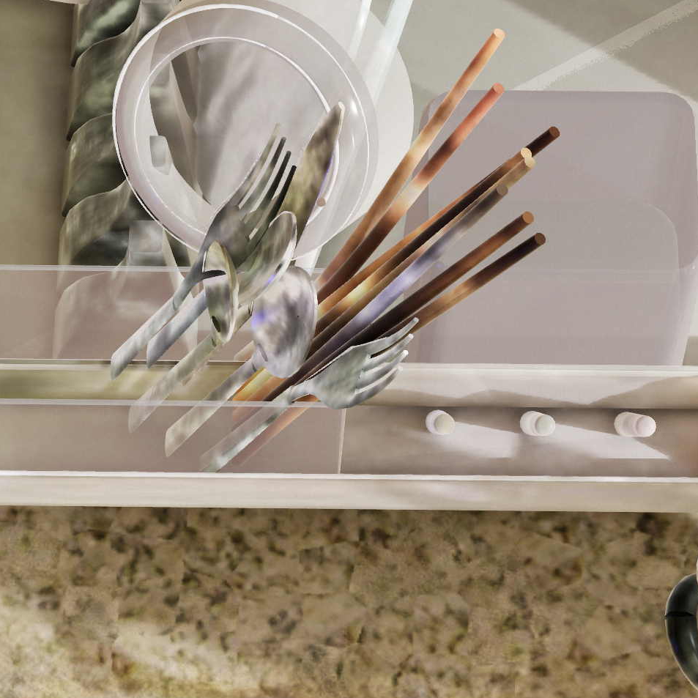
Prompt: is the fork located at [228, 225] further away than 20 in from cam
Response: yes

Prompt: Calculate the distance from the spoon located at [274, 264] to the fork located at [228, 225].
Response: 1.6 in

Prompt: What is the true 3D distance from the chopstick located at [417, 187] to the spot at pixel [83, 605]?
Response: 10.8 in

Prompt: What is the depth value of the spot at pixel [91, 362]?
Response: 38.9 in

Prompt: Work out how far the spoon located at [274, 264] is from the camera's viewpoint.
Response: 34.3 in

